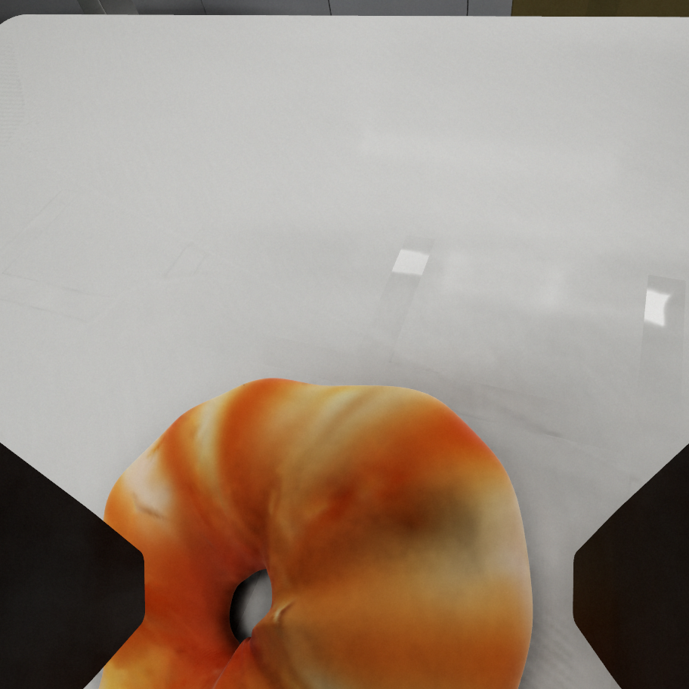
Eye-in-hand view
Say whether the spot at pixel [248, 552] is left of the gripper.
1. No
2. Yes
2
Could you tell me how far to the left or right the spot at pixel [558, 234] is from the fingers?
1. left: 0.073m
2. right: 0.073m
2
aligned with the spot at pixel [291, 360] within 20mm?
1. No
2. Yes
1
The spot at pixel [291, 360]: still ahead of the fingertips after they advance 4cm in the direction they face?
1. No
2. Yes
2
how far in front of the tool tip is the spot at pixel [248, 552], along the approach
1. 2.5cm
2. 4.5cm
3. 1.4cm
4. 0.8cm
1
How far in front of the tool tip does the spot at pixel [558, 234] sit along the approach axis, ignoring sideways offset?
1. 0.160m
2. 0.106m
2
